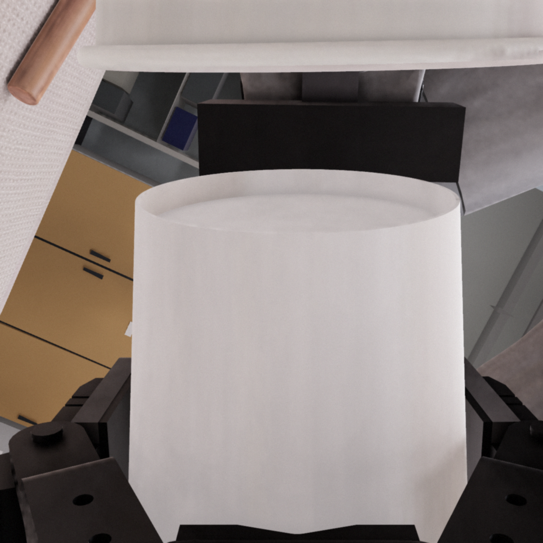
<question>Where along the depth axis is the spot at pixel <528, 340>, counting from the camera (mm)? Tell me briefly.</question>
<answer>I'd say 403 millimeters.</answer>
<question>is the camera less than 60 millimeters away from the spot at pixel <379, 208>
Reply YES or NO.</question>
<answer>NO.</answer>
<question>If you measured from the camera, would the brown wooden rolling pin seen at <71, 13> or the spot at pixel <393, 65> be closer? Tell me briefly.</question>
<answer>The spot at pixel <393, 65>, I think.</answer>
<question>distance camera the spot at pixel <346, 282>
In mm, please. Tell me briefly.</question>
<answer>81 millimeters from the camera.</answer>
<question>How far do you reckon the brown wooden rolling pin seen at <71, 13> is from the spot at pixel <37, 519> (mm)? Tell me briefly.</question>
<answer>That's roughly 537 millimeters.</answer>
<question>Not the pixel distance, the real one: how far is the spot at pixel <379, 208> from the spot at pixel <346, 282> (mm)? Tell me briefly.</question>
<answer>About 38 millimeters.</answer>
